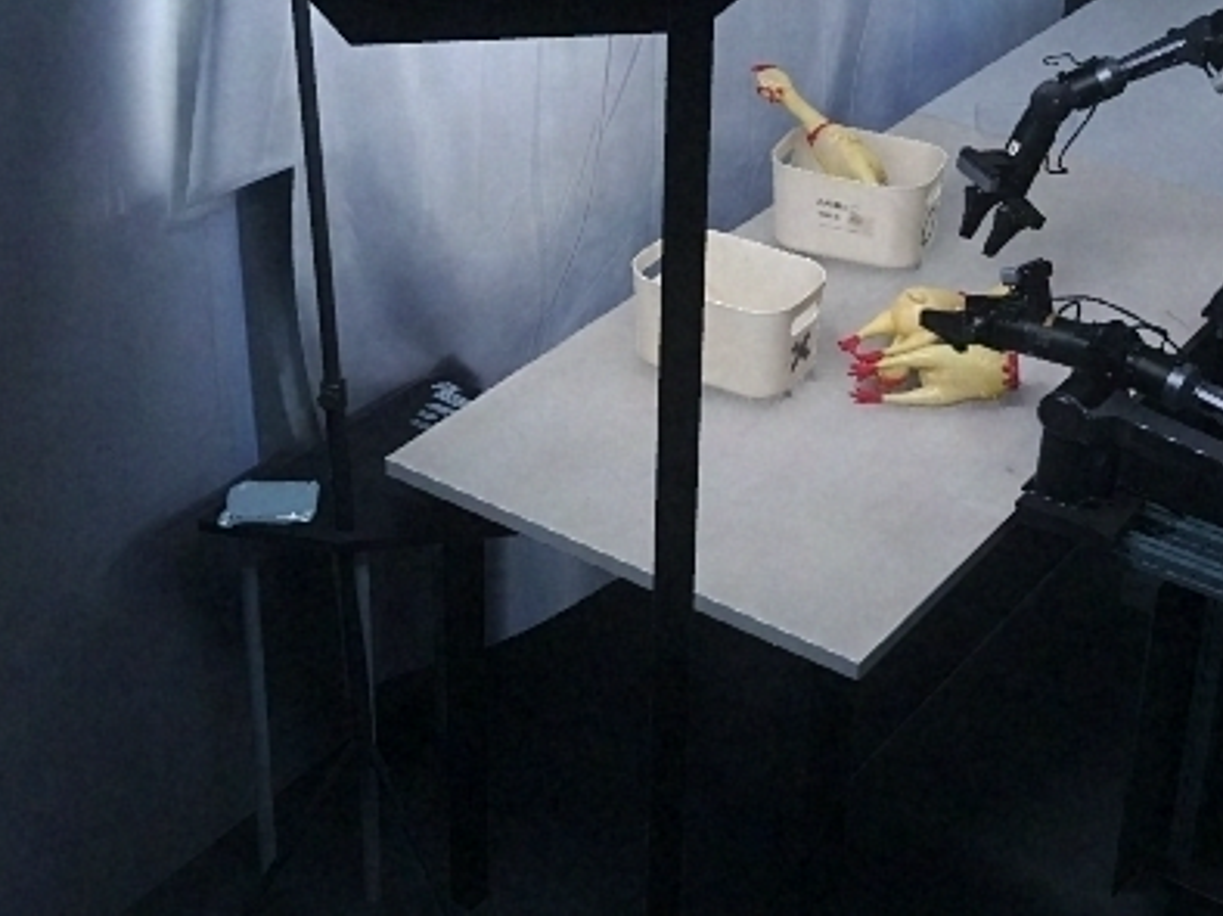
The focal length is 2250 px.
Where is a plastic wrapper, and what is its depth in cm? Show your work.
Position in the image: (293, 504)
Endpoints: (227, 504), (315, 504)
Size in the image = 315 − 227 = 88 px
True size ≈ 11.7 cm
Distance = focal length × true size / size in the image = 2250 × 11.7 / 88 = 299.1 cm
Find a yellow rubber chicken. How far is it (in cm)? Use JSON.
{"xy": [842, 150], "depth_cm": 340.9}
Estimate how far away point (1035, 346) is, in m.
2.71
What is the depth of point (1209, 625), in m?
2.78
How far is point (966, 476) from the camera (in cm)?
286.3
